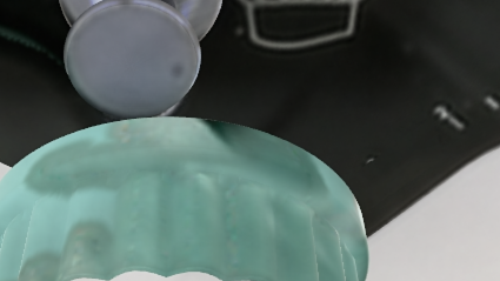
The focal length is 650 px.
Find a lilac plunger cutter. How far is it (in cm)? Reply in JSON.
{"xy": [135, 20], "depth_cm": 10.5}
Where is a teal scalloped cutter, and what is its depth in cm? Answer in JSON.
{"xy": [115, 225], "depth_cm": 8.7}
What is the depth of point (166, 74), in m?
0.110
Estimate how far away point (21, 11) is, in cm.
15.2
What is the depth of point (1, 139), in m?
0.177
